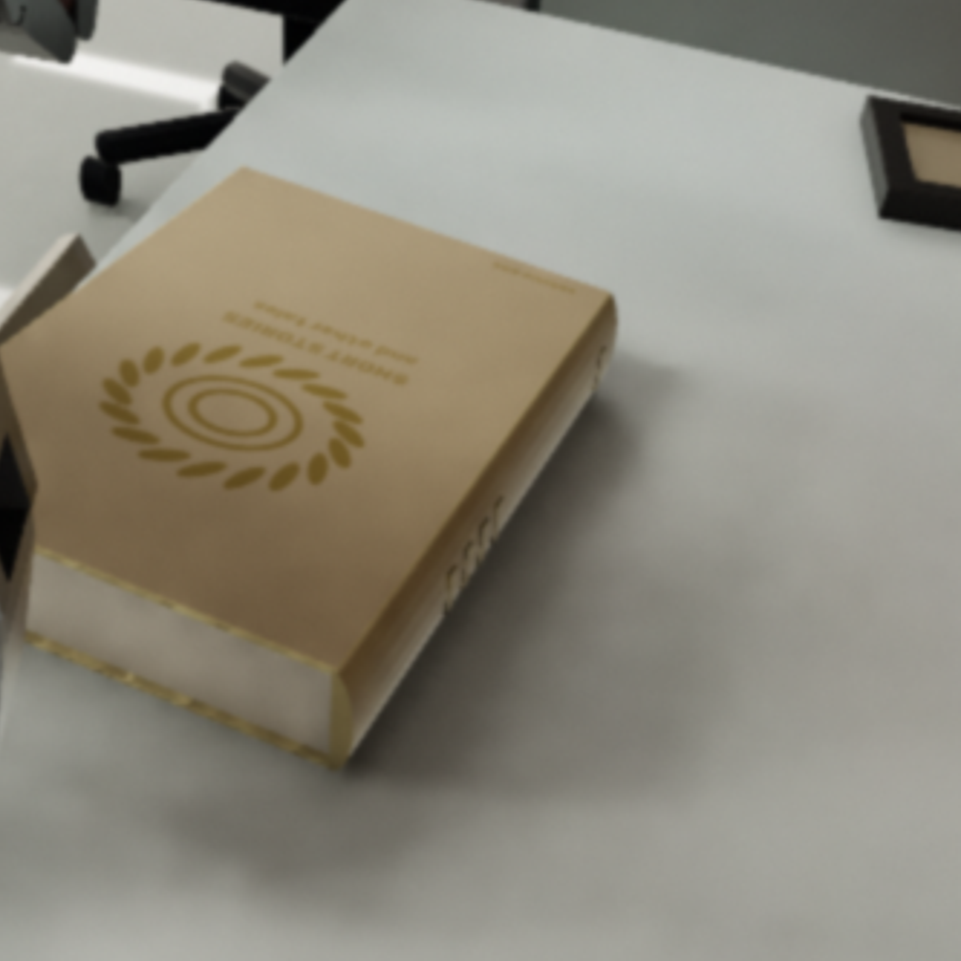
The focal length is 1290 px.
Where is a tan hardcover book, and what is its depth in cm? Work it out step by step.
Pixel: (269, 454)
Endpoints: (11, 339), (493, 540)
Apparent span = √((493 − 11)² + (540 − 339)²) = 522 px
Real span ≈ 16.4 cm
Depth = focal length × real span ÷ apparent span = 1290 × 16.4 ÷ 522 = 40.5 cm
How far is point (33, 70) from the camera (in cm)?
218.3
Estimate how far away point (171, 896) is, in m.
0.33
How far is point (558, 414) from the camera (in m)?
0.44
